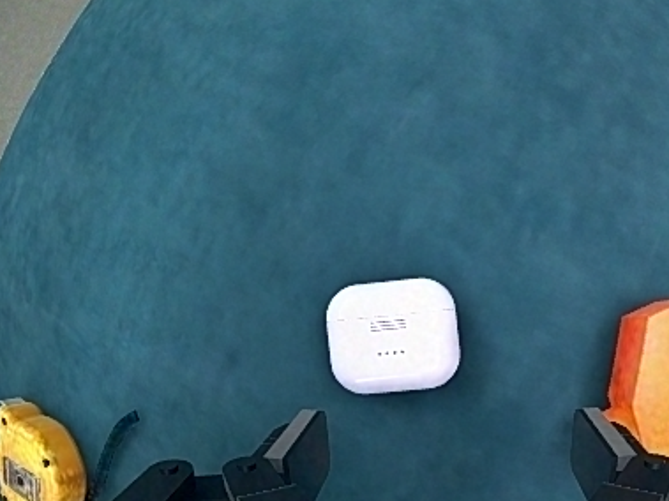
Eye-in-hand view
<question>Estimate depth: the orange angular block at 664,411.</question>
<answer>143 mm</answer>
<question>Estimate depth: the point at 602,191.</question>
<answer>190 mm</answer>
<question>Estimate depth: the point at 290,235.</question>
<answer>224 mm</answer>
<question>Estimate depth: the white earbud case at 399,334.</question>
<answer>183 mm</answer>
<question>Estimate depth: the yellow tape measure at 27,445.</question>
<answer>216 mm</answer>
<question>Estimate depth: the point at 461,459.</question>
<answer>190 mm</answer>
